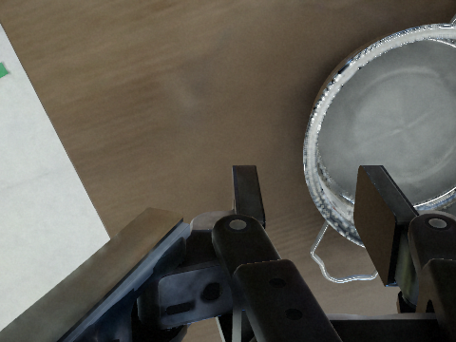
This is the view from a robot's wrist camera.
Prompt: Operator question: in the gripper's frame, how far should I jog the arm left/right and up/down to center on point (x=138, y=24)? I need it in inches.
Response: left: 2.4 inches, up: 1.7 inches

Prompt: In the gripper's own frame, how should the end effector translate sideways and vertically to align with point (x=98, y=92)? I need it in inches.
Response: left: 3.2 inches, up: 0.5 inches

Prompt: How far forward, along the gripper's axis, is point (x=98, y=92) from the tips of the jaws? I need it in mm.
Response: ~77 millimetres

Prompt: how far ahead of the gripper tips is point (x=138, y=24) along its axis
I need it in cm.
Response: ~7.7 centimetres

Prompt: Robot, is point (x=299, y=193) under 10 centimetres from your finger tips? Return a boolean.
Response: true

